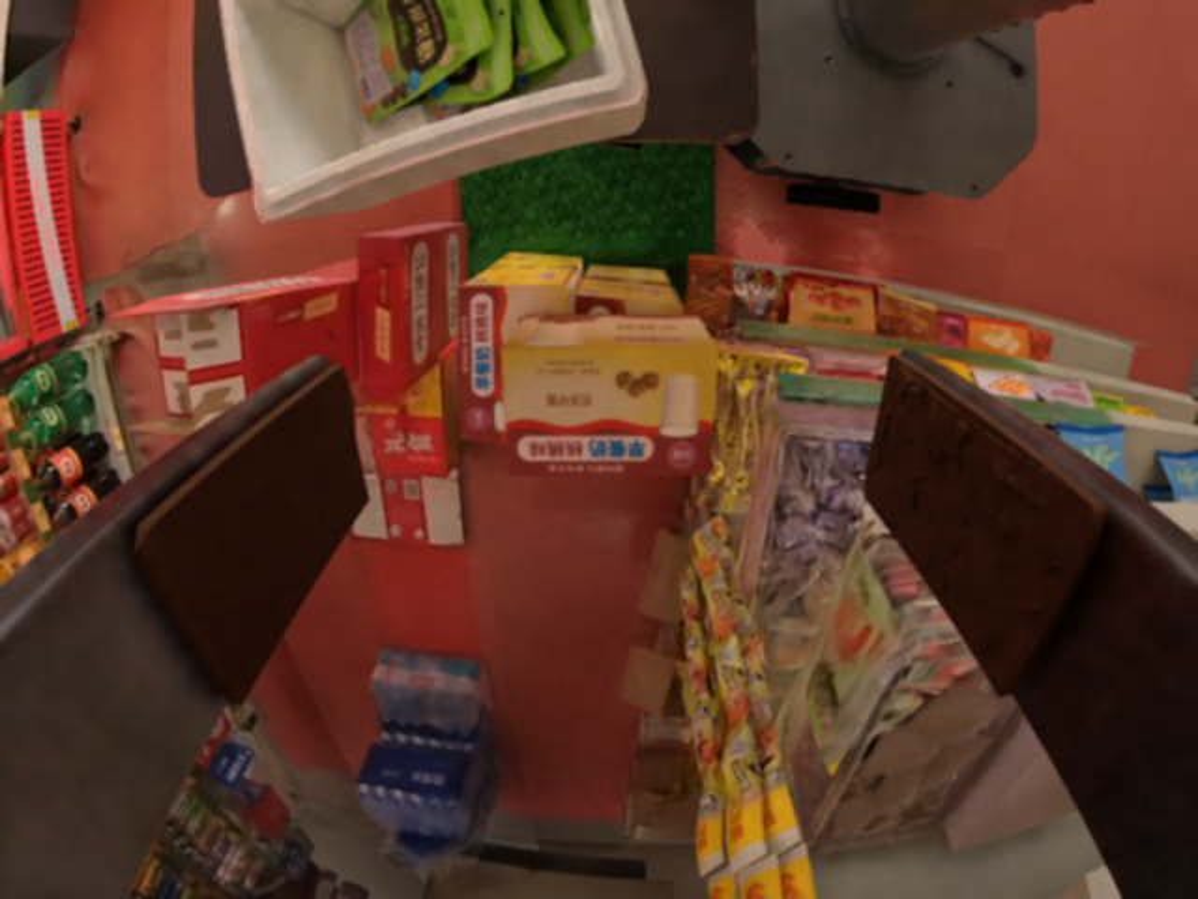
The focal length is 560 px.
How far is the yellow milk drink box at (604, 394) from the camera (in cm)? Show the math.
True size ≈ 26.6 cm
Edge pixels: (504, 394), (714, 394)
Size in pixels = 714 - 504 = 210 px
Depth = focal length × true size / size in pixels = 560 × 26.6 / 210 = 70.9 cm
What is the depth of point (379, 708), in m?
1.61
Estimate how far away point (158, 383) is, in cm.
137.0
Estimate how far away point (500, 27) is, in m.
0.33
